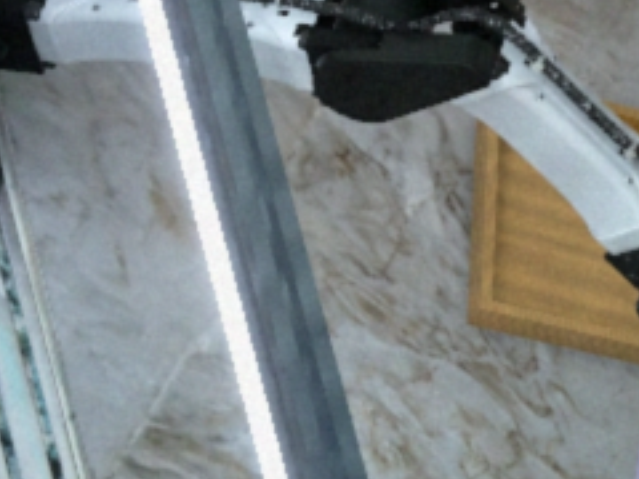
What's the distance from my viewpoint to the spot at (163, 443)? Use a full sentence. Seen from the camera, the spot at (163, 443) lies at a depth of 14.0 feet.
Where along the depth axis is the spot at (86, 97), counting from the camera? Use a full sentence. From the lens, the spot at (86, 97) is about 14.3 feet away.
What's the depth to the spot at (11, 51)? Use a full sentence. Relative to the camera, the spot at (11, 51) sits at a depth of 13.8 feet.
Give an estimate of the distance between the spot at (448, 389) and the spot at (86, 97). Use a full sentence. Taking depth into account, the spot at (448, 389) and the spot at (86, 97) are 1.0 feet apart.
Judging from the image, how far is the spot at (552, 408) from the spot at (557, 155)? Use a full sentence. Measured in 3D, the distance from the spot at (552, 408) to the spot at (557, 155) is 1.0 feet.
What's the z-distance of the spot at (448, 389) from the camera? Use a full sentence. The spot at (448, 389) has a depth from the camera of 14.3 feet.
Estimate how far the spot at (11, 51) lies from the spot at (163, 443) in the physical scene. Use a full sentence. Measured in 3D, the distance from the spot at (163, 443) to the spot at (11, 51) is 0.9 feet.
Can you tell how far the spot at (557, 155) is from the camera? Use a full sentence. The range from the camera to the spot at (557, 155) is 13.6 feet.
